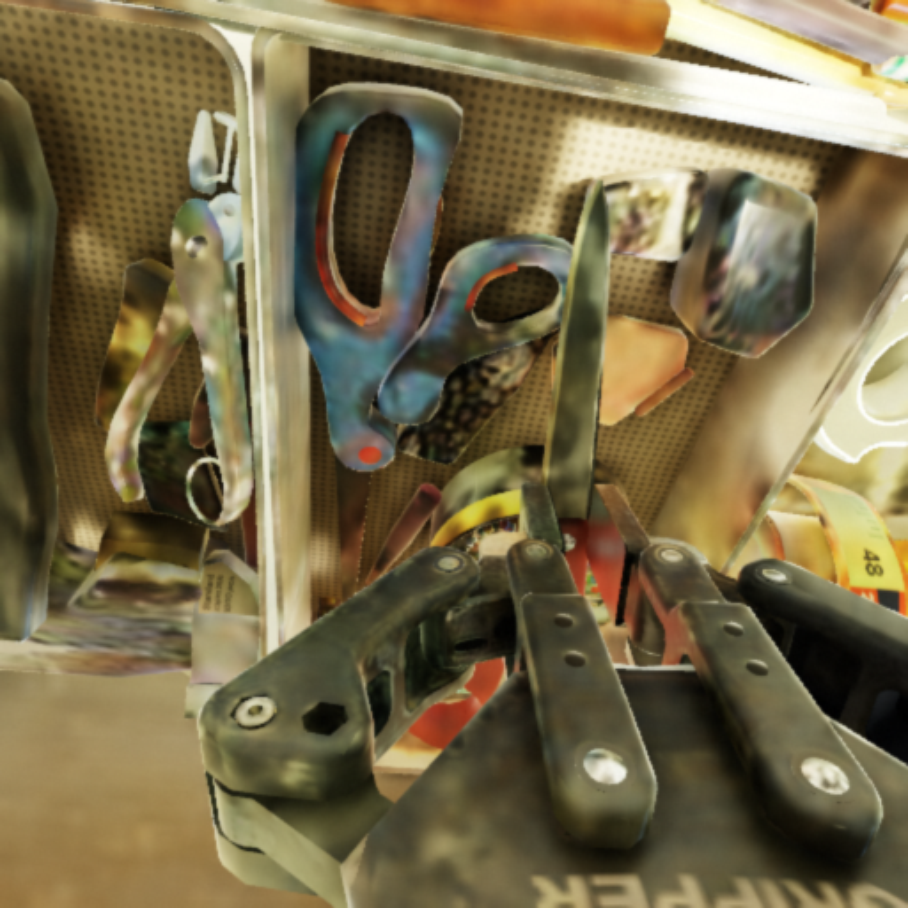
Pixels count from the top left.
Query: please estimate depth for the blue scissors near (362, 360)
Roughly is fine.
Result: 18 cm
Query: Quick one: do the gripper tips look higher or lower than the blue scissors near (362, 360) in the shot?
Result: lower
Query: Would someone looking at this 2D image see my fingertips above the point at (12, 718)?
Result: yes
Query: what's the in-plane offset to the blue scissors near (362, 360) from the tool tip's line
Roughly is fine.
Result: 6 cm to the left and 4 cm up
